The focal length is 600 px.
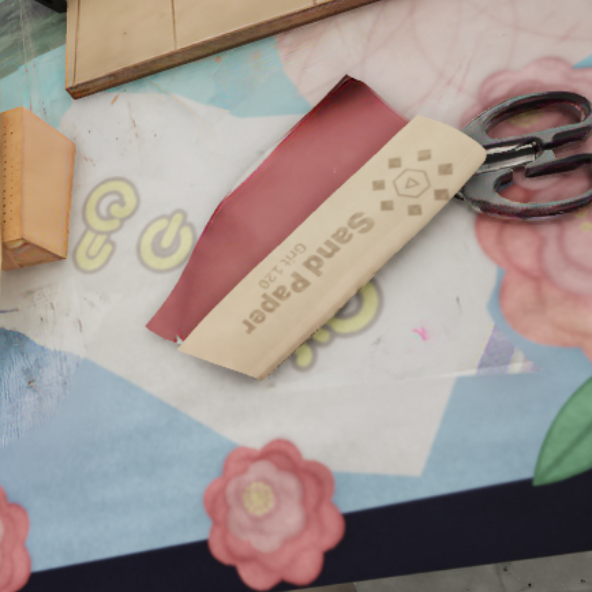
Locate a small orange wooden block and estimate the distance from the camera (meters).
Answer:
(26, 209), 0.417 meters

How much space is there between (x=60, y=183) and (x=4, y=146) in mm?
50

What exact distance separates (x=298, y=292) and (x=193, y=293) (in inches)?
3.35

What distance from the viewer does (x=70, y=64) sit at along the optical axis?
19.83 inches

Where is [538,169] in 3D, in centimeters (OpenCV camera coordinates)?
(14.1, -7.4, 38.5)

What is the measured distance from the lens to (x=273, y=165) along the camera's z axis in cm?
43.1

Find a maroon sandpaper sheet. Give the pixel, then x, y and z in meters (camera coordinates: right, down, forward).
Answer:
(266, 227), at (-0.022, -0.047, 0.417)

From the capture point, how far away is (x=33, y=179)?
1.413 feet

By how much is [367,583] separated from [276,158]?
0.64 metres

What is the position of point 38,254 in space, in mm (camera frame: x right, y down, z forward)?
(-199, -32, 440)

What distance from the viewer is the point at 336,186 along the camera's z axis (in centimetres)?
41.2

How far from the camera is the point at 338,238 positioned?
0.37 meters

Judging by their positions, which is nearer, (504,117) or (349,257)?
(349,257)

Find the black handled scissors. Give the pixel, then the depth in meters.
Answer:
(498, 206), 0.380 meters

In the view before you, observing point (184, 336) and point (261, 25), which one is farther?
point (261, 25)

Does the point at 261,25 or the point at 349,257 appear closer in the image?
the point at 349,257

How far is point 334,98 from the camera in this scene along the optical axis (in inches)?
16.91

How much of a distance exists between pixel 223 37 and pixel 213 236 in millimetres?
166

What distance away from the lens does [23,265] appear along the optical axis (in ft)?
1.50

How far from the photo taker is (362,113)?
0.42 metres
